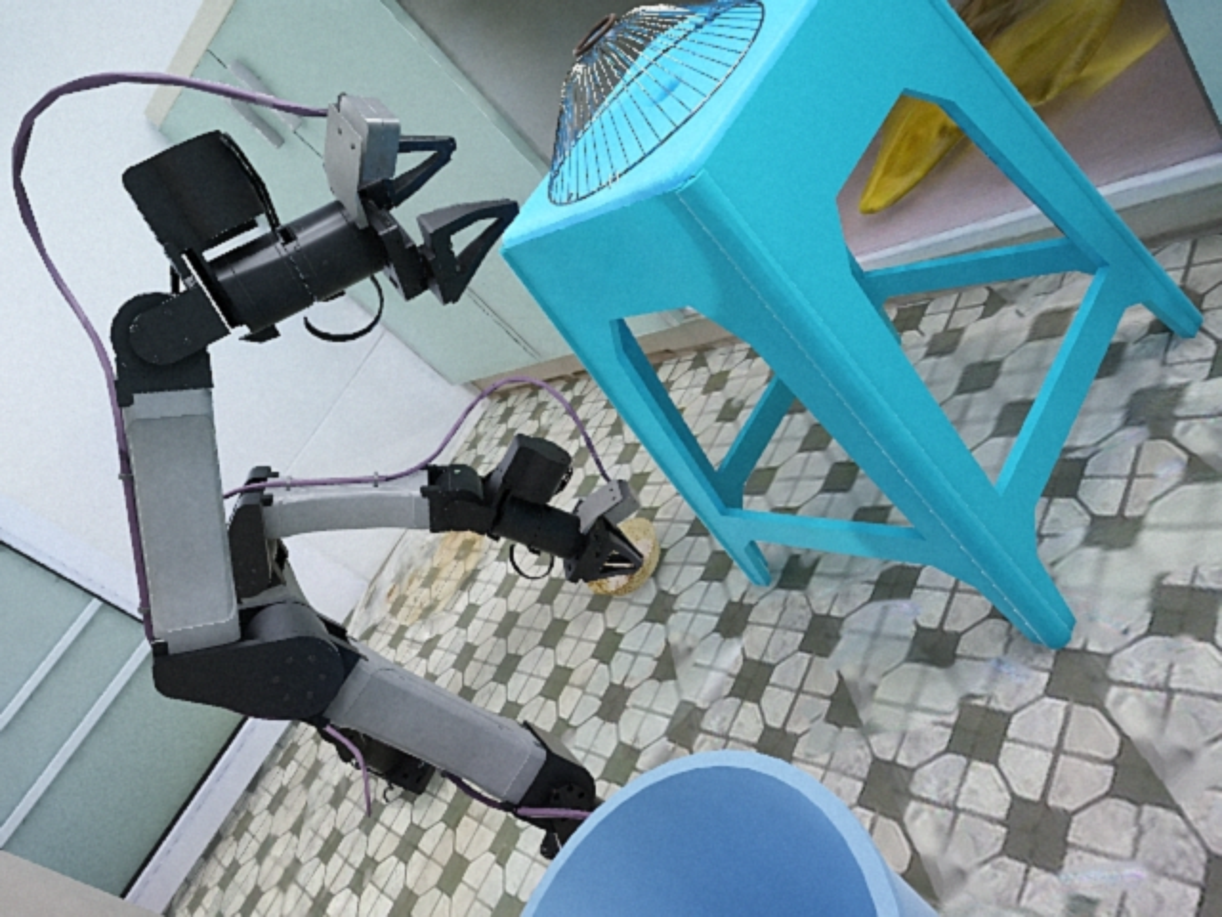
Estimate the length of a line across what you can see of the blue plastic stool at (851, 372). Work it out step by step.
Actual span ≈ 43.9 cm
Opposite edges: (689, 505), (1088, 179)
Apparent span = √((1088 - 689)² + (505 - 179)²) = 515 px
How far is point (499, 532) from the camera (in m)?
1.07
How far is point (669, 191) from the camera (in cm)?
55.8
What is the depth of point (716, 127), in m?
0.56
